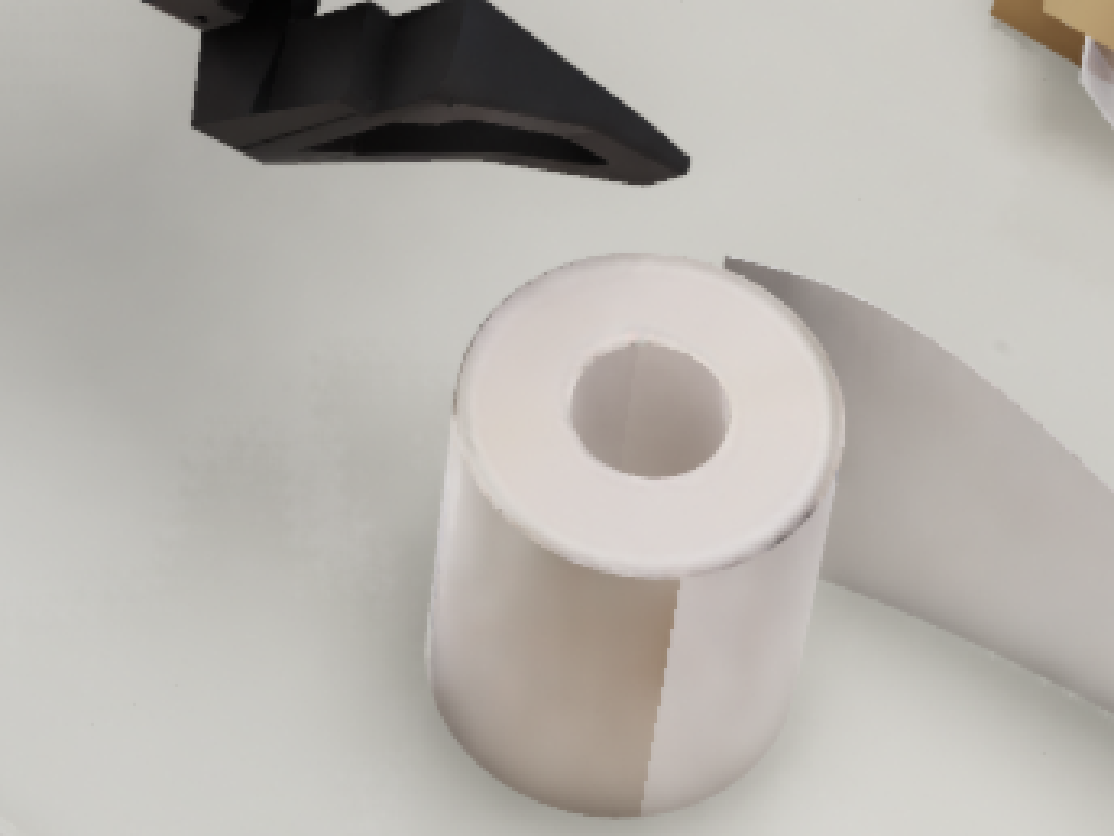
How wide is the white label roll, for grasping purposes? 0.07 m
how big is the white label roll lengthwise 0.11 m
